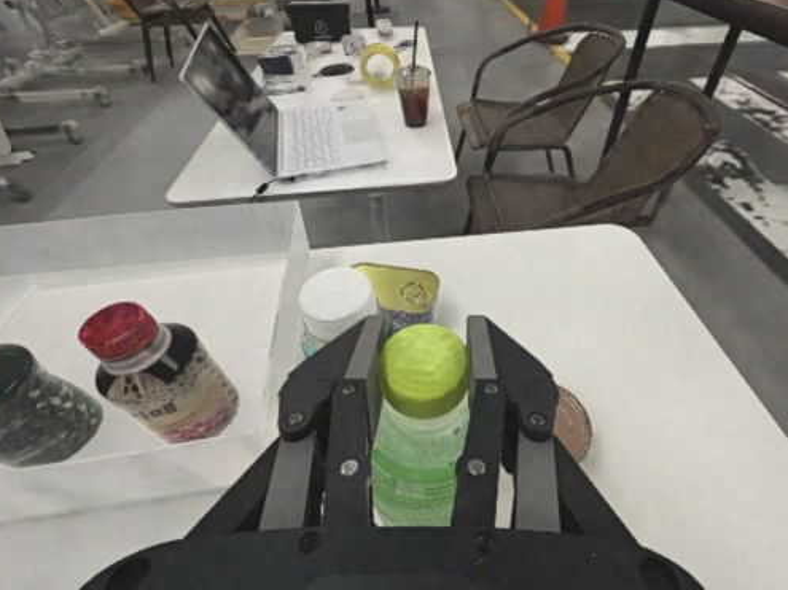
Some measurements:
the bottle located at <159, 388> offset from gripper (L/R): left by 18.5 cm
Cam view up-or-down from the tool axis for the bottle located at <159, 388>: down
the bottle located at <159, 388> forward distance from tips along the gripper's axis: 8.7 cm
